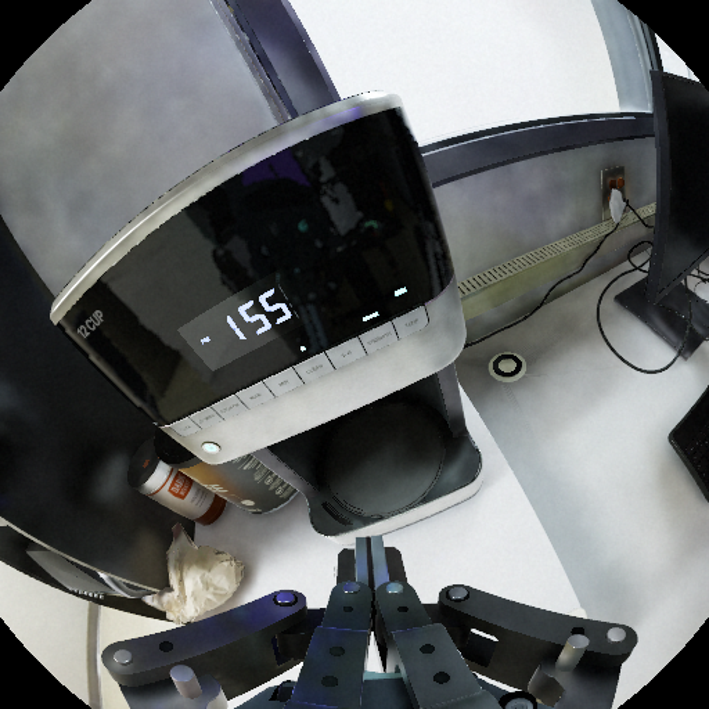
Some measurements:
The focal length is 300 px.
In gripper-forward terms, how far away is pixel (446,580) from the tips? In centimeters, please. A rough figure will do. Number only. 15
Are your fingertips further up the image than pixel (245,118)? no
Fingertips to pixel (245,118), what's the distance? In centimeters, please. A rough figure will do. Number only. 41
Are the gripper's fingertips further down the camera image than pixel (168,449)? yes
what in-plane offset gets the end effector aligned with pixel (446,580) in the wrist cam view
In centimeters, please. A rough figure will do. right 9, down 13
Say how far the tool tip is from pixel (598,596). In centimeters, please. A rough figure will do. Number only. 42
